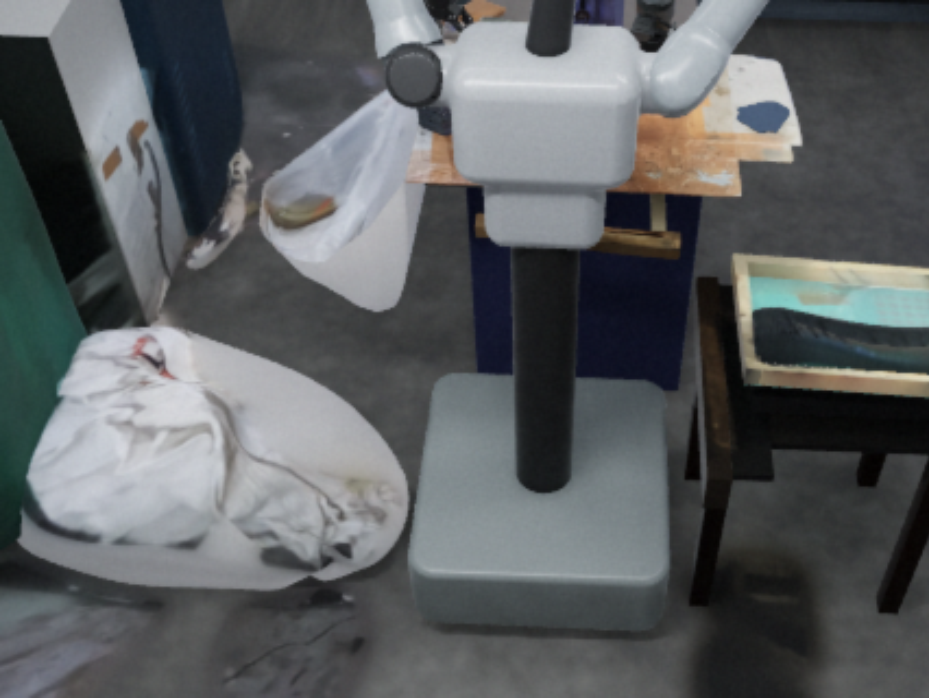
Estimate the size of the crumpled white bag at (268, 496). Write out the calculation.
Physical size ≈ 93.3 cm
Edge pixels: (48, 422), (396, 539)
Size in the image = √((396 − 48)² + (539 − 422)²) = 367 px
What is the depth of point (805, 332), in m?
2.299
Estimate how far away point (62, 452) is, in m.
2.893
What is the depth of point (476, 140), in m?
1.958
